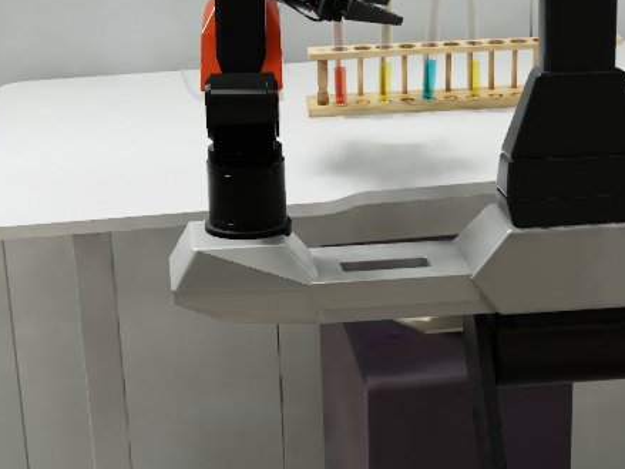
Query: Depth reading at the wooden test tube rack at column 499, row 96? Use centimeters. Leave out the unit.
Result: 214
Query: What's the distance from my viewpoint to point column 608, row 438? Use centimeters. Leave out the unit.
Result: 268
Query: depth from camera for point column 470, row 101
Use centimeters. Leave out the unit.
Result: 212
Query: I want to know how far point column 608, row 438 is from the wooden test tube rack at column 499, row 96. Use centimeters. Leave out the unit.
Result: 79
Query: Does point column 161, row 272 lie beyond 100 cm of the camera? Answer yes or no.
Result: Yes.
